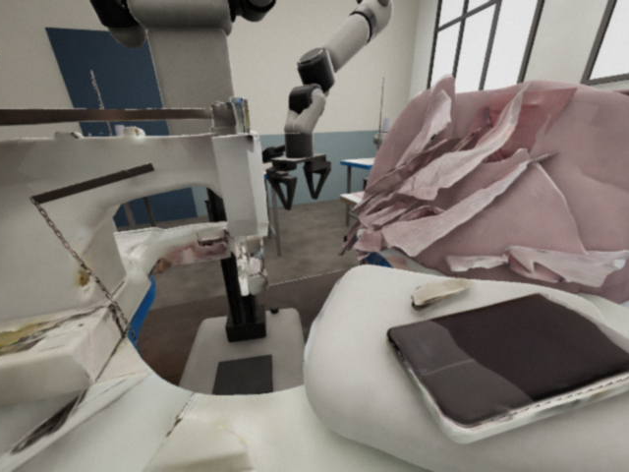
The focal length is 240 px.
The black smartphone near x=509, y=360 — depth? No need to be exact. The depth is 0.17 meters.
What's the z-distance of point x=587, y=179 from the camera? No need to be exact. The camera is 0.43 meters from point x=587, y=179.
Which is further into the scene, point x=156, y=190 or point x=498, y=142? Point x=498, y=142 sits farther back.
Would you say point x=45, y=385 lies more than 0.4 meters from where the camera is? no
